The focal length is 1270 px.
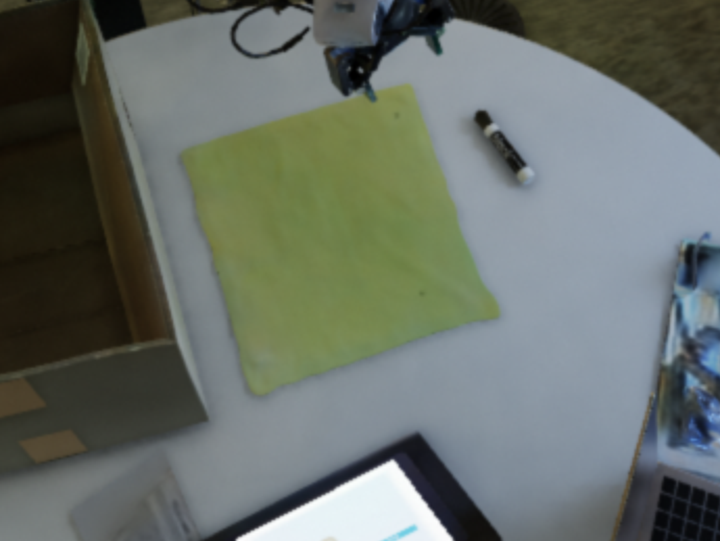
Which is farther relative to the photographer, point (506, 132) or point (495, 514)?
point (506, 132)

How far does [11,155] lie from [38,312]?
23.3 centimetres

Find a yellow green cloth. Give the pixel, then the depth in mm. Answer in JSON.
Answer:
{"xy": [284, 228], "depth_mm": 1612}

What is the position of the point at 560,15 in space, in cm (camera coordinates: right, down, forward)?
(41.2, -52.3, 264.4)

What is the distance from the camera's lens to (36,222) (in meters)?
1.609

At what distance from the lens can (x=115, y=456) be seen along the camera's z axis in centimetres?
148.4

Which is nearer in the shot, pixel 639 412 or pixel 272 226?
pixel 639 412

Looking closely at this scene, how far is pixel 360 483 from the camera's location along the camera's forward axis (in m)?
1.438

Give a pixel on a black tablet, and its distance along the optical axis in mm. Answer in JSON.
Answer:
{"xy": [385, 496], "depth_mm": 1413}

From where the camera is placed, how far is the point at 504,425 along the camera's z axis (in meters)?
1.499

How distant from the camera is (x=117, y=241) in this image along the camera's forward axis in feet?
4.683

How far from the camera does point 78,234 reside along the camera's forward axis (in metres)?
1.600

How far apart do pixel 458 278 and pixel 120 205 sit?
0.436 m

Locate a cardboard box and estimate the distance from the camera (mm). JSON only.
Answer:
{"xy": [15, 270], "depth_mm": 1583}

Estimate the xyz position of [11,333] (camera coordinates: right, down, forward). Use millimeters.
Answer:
(-429, 77, 1545)

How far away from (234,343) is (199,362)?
1.93 inches

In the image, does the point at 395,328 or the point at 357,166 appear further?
the point at 357,166

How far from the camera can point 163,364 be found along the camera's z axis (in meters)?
1.306

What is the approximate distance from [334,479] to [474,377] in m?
0.214

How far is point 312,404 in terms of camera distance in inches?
59.52

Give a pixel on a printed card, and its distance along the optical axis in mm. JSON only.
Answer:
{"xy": [128, 533], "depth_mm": 1439}
